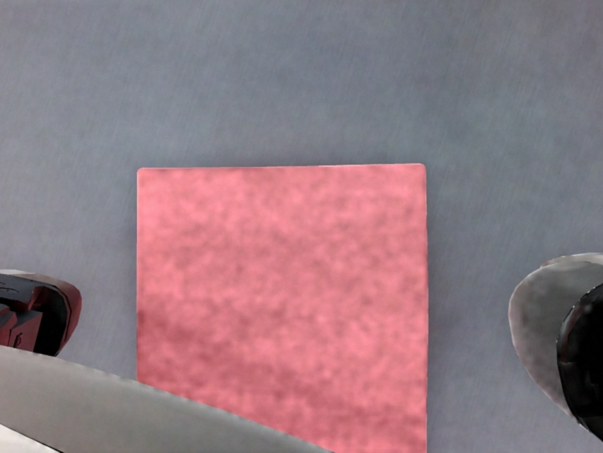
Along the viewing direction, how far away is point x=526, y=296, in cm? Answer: About 11.8 centimetres.
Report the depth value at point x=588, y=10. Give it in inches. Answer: About 7.3 inches.
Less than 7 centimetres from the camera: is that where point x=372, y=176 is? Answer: Nope.
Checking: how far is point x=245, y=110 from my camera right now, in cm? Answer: About 18.5 centimetres.
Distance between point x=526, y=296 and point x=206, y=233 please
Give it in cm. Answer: About 6.4 centimetres.
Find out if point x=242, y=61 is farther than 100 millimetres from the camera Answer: Yep.
